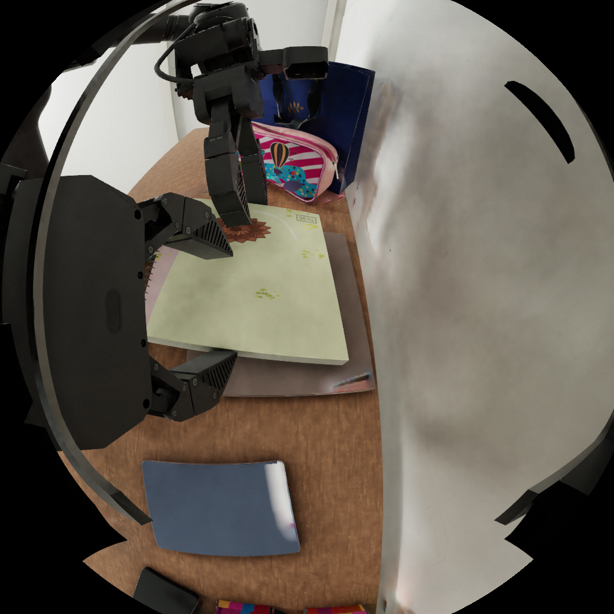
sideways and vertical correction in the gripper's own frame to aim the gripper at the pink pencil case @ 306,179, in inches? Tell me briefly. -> Go 2.3in right and 8.1in up.
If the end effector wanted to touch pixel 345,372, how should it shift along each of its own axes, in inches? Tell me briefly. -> Go 4.4in right, 2.8in down and 1.6in forward.
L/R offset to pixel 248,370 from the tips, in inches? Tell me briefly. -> Estimate: 0.5in right.
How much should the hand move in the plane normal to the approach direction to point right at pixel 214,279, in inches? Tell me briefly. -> It's 0.7in left and 1.0in up.
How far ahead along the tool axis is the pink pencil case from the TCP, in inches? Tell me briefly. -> Approximately 6.3in.
